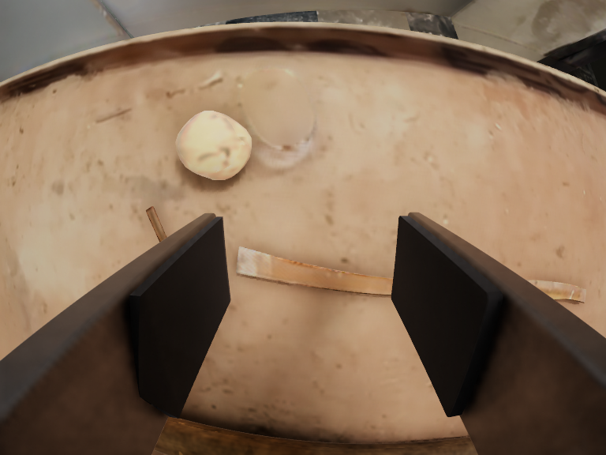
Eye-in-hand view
Q1. What distance is the long thin wooden strip at x=272, y=266 from the camera at?
A1. 14.3 cm.

Q2. What distance is the small wooden stick at x=155, y=223 from the camera at?
A2. 14.9 cm.

Q3. What distance is pixel x=224, y=246 from the camera at?
A3. 9.1 cm.

Q4. What distance is pixel x=374, y=449 from the camera at?
A4. 12.9 cm.

Q5. What distance is pixel x=356, y=268 from the camera at?
A5. 14.7 cm.

